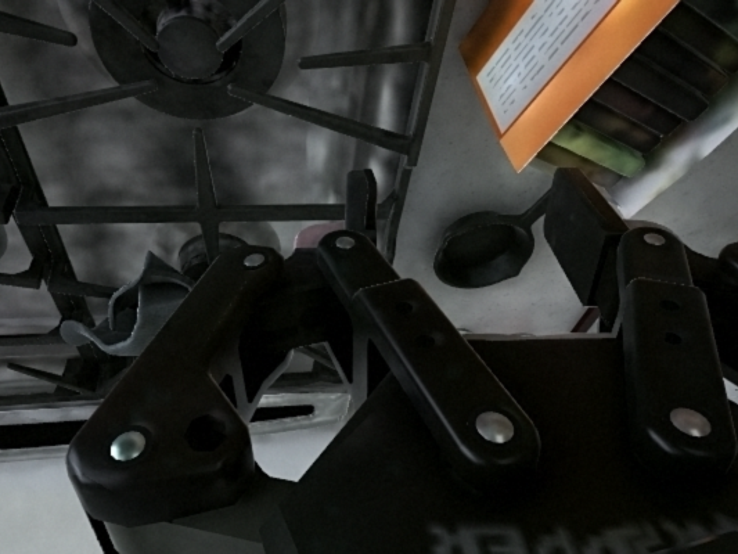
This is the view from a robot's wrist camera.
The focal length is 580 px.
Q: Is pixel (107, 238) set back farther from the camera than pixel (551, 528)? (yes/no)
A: Yes
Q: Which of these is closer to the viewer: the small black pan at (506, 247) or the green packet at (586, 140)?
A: green packet
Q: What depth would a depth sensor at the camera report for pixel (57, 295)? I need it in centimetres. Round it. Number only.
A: 50
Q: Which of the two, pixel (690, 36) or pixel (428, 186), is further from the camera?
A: pixel (428, 186)
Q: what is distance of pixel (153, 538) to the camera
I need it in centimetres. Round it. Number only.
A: 8
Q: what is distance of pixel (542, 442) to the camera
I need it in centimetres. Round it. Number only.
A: 8
